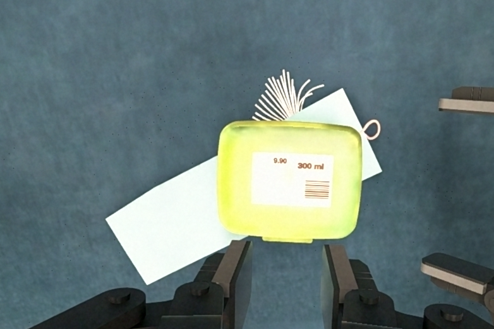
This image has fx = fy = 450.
In this image, how far are the gripper's fingertips from the green box at x=306, y=175? Roughly is fine. Reply in plain English.
Distance is 0.13 m.

Whether the surface at x=244, y=205 is to the gripper's right.
Nope

Starting from the current fingertip position, how should the arm move in the gripper frame to reach the surface at x=260, y=324? Roughly is fine. Reply in plain English.
Estimate: 0.03 m to the left, 0.13 m down and 0.20 m forward.

how far till the fingertips are even with the surface at x=244, y=205
Roughly is fine. Reply in plain English.
About 0.13 m, forward only.

